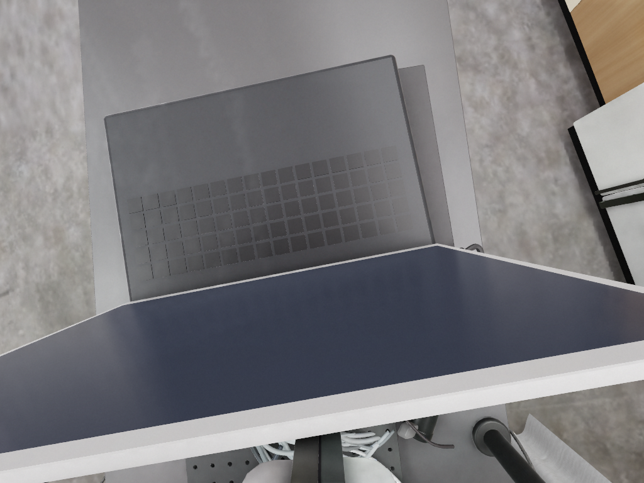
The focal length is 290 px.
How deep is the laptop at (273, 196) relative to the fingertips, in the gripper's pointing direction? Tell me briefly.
Close to 8.9 inches.
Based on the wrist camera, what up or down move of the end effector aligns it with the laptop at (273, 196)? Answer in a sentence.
I'd say 3.1 inches up.
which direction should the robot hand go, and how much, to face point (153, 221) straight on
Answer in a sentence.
Move the gripper 7.3 inches left and 2.0 inches up.
